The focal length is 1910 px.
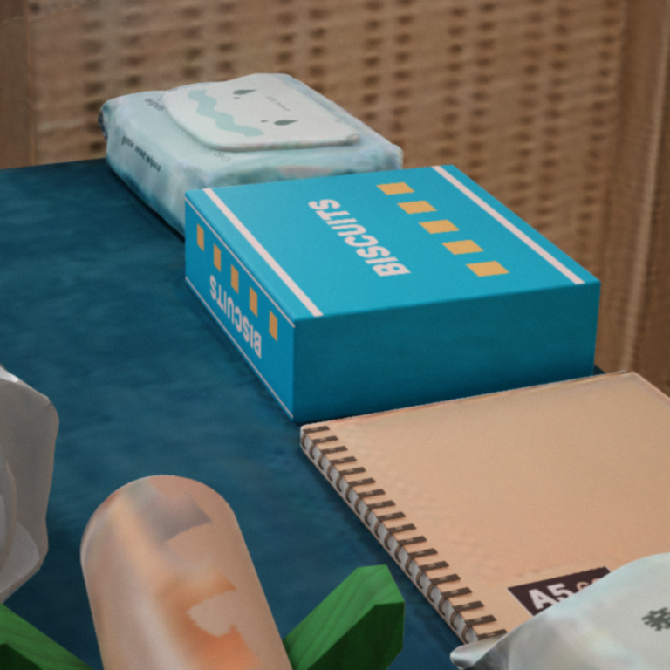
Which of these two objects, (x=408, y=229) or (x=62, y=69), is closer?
(x=408, y=229)

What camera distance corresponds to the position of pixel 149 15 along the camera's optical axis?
1112 mm

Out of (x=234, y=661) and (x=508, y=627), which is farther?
(x=508, y=627)

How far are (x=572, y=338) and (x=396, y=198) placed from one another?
0.13 metres

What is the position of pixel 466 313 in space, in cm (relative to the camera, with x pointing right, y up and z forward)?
(5.4, 0.9, 79.1)

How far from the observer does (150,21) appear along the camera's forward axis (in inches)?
43.86

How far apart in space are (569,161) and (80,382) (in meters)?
0.59

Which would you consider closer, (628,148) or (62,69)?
(62,69)

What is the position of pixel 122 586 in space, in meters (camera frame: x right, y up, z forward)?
(-0.034, -0.040, 0.306)

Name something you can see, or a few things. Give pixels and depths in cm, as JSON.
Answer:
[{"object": "blue cookie box", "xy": [367, 313], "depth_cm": 77.5}]

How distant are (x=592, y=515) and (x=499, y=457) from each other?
5.3cm

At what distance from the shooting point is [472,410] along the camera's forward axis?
775 mm

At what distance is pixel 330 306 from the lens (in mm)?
776

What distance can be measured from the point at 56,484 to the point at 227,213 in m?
0.19

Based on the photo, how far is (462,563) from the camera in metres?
0.67

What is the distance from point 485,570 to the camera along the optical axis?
26.03 inches

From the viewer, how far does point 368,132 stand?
996 millimetres

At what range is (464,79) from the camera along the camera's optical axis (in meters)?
1.25
